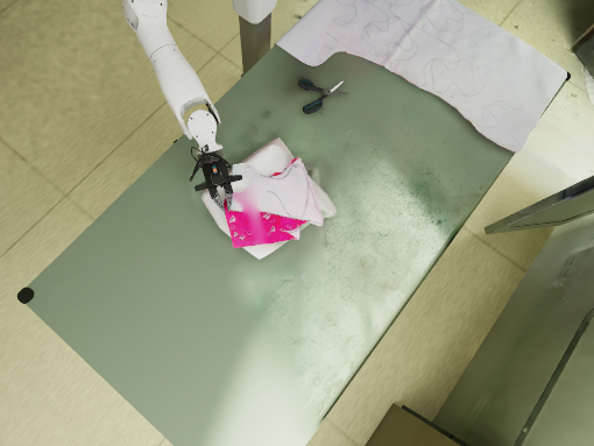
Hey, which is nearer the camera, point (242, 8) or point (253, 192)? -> Point (253, 192)
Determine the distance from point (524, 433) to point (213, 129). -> 159.2 cm
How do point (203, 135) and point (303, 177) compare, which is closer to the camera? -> Point (203, 135)
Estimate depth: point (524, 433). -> 116.5 cm
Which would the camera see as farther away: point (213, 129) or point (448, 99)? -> Point (448, 99)
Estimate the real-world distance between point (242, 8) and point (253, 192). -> 71.1 cm
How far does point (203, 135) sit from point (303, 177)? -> 36.7 cm
